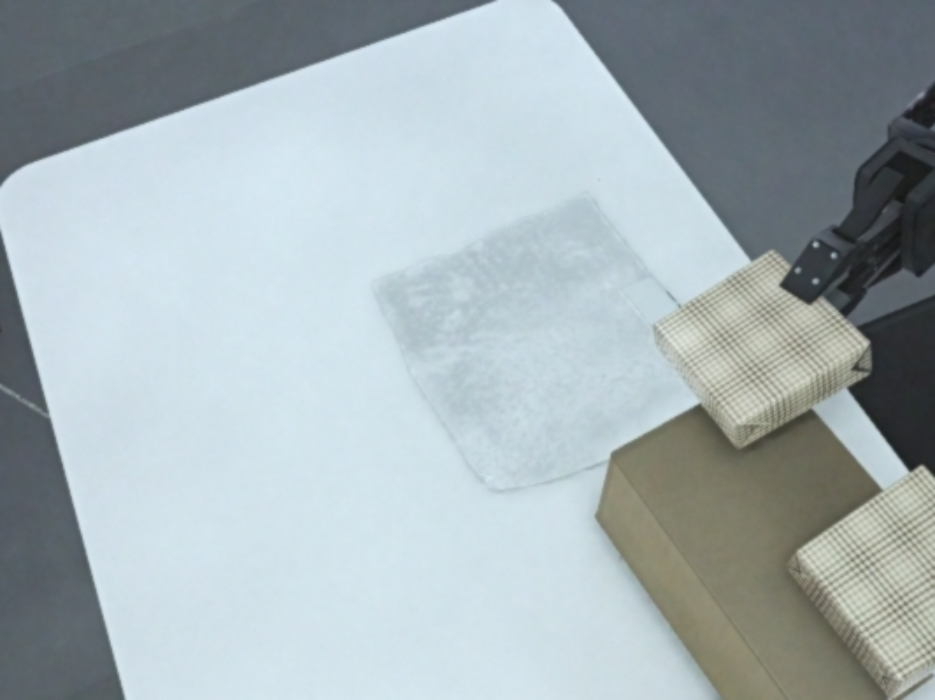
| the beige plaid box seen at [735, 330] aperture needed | 10.5 centimeters |
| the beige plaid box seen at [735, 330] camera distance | 66.0 centimeters |
